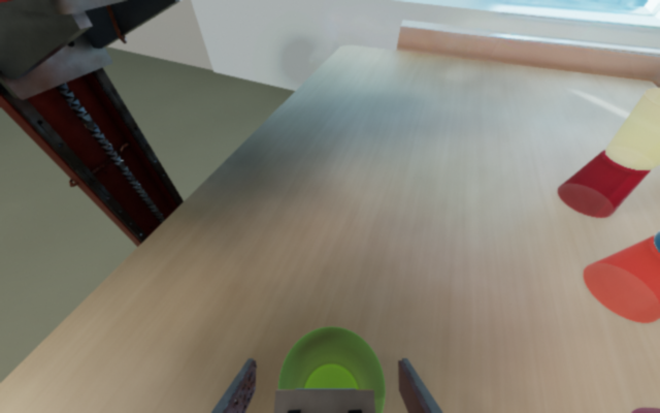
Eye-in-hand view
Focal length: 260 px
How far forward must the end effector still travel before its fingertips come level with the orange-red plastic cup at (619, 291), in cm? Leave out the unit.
11.8
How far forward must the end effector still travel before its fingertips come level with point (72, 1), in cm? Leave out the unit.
1.6
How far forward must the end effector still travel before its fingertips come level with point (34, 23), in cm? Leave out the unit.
5.0
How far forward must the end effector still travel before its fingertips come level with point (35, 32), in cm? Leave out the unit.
5.8
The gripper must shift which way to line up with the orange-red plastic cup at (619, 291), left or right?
right
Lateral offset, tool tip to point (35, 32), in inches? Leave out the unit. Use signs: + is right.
-11.1
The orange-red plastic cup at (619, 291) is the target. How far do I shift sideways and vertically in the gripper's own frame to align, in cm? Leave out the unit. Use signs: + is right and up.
32.6, 2.5
